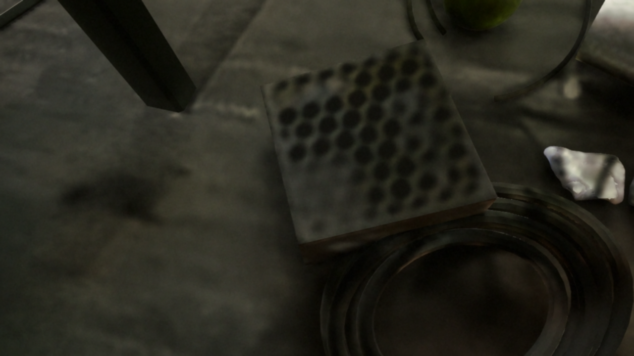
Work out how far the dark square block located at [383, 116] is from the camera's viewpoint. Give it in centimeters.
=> 33.7 centimetres.
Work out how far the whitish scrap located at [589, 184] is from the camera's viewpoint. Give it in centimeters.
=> 35.0 centimetres.
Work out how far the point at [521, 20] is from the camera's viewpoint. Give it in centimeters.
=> 43.7 centimetres.
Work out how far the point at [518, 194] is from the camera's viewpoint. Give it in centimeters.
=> 36.4 centimetres.
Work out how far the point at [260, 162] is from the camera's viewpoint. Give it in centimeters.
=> 40.7 centimetres.
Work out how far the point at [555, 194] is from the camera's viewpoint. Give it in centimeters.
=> 37.2 centimetres.
